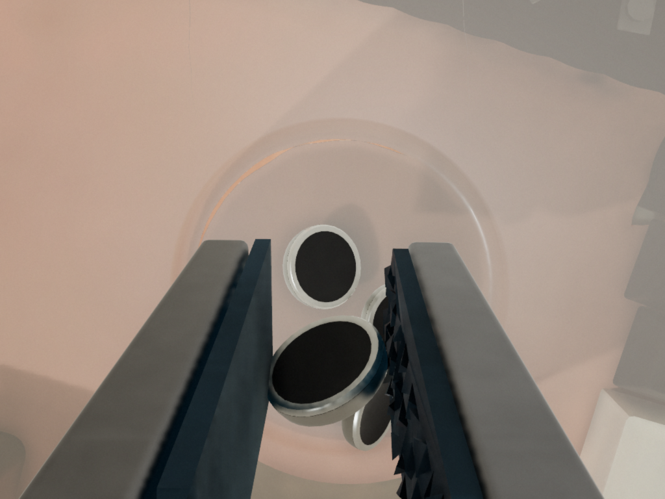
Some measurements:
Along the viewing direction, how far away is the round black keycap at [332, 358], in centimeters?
9.2 centimeters

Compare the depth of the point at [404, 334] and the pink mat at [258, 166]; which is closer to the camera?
the point at [404, 334]

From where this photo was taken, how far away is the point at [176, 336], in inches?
2.5 inches

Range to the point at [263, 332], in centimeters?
8.5 centimeters

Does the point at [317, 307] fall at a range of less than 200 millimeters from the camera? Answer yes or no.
yes

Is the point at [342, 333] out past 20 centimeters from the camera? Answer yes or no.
no

